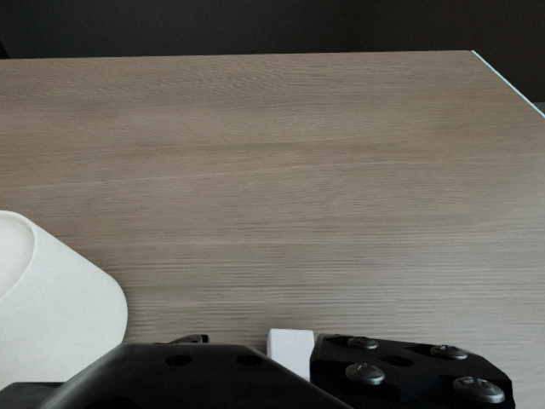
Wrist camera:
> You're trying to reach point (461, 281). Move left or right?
right
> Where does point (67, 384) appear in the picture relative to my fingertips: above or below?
below
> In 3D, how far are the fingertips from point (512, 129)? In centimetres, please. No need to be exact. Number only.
30
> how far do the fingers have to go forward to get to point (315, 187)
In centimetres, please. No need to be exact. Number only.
11
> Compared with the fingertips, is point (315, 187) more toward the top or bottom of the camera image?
top
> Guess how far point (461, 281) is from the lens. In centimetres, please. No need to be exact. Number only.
18
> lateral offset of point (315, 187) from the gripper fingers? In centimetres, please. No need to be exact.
right by 5
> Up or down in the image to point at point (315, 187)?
up
